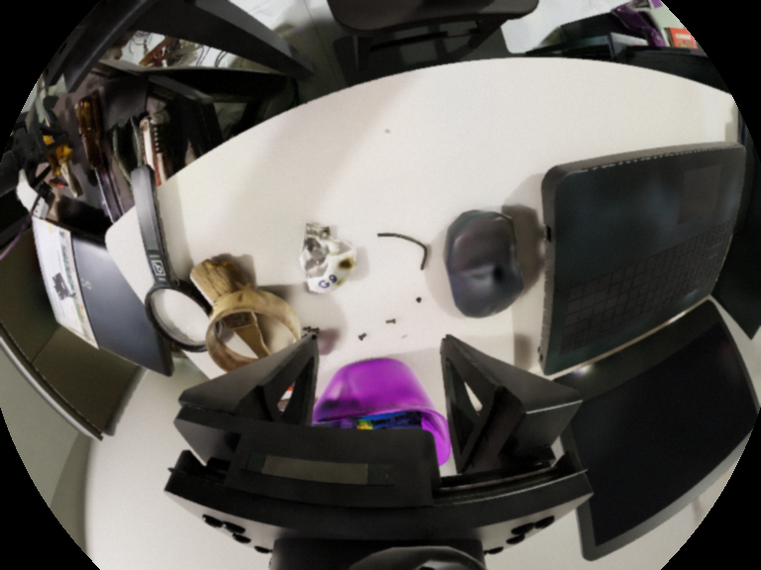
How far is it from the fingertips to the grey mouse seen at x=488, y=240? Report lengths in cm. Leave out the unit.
11.2
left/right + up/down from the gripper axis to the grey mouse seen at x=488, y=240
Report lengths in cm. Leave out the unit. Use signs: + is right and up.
[+7.9, +3.5]
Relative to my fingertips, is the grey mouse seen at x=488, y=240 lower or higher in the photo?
higher
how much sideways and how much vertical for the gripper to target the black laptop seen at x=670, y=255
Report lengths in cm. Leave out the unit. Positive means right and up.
[+32.3, +3.8]
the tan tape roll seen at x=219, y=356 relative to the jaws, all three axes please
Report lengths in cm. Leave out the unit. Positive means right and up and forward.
[-15.5, -7.4, +6.4]
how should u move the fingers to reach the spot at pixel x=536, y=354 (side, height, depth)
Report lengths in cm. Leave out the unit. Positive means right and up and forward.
[+20.7, -13.4, +13.3]
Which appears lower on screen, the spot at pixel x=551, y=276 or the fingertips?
the fingertips
